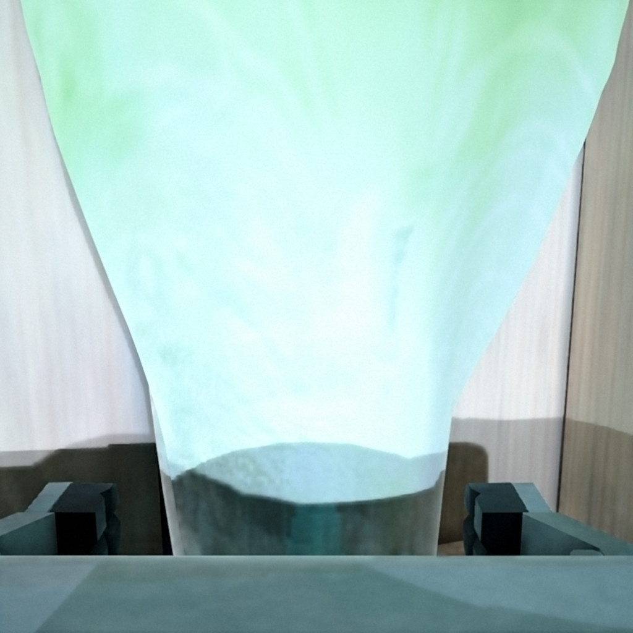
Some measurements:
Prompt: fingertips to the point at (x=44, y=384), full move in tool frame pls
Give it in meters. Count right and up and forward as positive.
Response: (-0.068, 0.019, 0.037)

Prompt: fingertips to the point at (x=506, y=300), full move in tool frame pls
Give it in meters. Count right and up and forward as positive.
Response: (0.052, 0.044, 0.022)

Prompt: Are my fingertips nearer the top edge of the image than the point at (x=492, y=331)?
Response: no

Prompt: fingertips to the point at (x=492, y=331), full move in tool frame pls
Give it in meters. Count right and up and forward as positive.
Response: (0.050, 0.036, 0.024)

